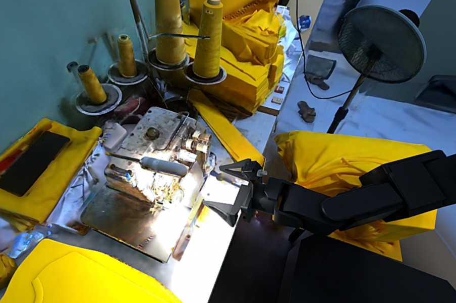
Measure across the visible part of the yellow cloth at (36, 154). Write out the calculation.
True span ≈ 24.5 cm
Opposite edges: (3, 210), (57, 122)
Apparent span = √((57 − 3)² + (210 − 122)²) = 103 px
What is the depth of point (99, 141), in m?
0.71
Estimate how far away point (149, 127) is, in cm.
48.3
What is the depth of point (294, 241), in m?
1.22
